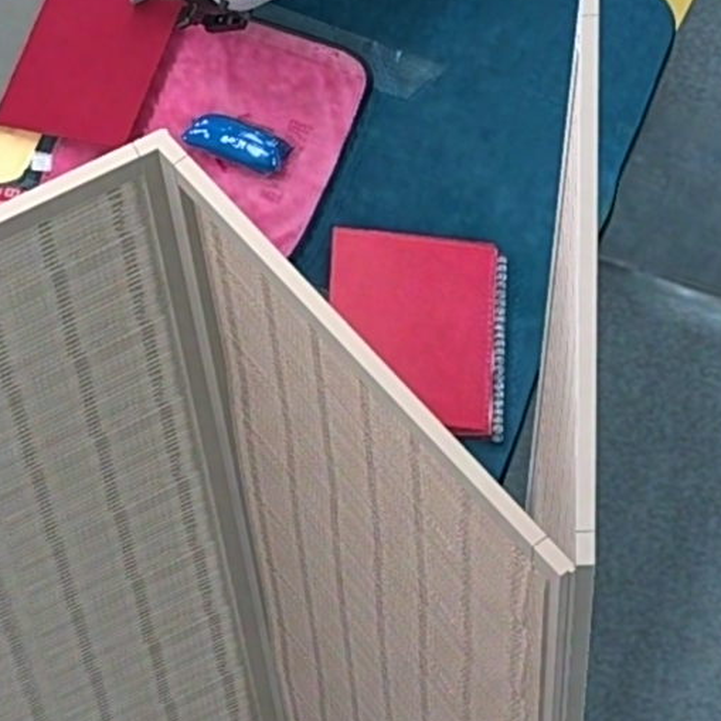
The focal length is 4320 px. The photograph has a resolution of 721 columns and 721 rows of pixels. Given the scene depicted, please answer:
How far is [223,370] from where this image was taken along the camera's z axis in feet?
12.87

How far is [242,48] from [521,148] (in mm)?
322

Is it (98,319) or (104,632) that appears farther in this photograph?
(104,632)

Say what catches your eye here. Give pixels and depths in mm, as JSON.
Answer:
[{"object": "folding screen", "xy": [298, 605], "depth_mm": 4314}, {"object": "blue snack bar", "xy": [244, 146], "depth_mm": 4574}]

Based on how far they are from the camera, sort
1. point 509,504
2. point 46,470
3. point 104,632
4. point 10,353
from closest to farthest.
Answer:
point 509,504 → point 10,353 → point 46,470 → point 104,632

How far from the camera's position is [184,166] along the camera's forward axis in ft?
11.59

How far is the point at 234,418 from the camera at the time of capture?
13.167 ft

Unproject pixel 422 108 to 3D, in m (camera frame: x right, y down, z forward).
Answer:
(0.067, -0.270, 4.635)

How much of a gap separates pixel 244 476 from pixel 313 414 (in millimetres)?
408

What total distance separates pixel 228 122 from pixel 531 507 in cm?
52.6

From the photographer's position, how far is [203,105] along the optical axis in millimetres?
4635

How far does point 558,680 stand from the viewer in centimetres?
359.7

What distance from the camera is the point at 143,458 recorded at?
13.339 feet

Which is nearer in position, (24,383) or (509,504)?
(509,504)

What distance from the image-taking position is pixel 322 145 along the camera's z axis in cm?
460.9

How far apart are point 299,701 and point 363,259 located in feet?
1.60

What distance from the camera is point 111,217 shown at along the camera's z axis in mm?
3619

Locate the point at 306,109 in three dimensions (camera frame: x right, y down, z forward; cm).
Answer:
(-5.8, -26.8, 462.7)
